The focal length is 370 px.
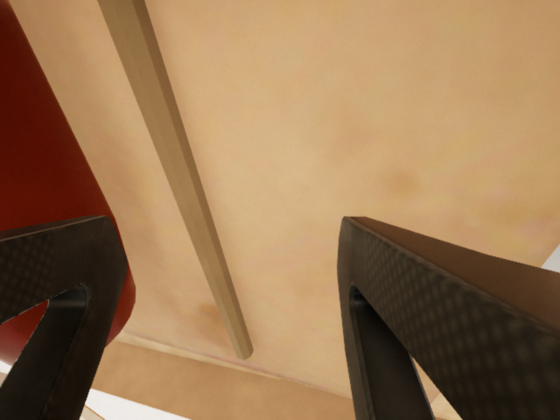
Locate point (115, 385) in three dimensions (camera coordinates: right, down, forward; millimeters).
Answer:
(-116, 125, 261)

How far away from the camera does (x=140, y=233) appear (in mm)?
139

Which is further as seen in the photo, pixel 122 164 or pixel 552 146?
pixel 122 164

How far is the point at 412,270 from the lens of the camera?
0.034 metres

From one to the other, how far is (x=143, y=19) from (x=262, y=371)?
0.181m

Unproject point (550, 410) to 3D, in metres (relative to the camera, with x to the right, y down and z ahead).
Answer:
(0.013, 0.010, 0.018)

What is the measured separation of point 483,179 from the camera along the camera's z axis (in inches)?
3.25

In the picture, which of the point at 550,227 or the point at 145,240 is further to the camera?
the point at 145,240

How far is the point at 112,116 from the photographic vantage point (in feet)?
0.334

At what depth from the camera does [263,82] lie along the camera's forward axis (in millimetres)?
81

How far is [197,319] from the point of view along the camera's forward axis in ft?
0.589

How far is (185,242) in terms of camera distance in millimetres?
135

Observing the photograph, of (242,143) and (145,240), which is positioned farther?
(145,240)

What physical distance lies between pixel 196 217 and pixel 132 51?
0.160 ft

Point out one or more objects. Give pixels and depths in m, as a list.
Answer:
- long brown rod (179, 171): 0.097 m

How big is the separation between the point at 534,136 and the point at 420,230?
3.5 centimetres

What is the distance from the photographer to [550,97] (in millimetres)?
67

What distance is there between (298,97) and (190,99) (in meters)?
0.028
